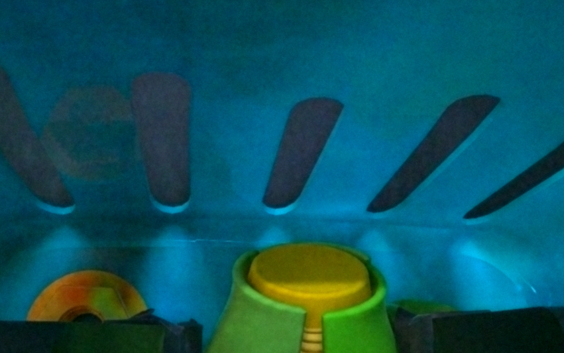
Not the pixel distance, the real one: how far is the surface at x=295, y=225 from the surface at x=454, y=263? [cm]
5cm
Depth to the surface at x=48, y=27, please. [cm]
10cm
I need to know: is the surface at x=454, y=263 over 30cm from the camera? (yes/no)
No
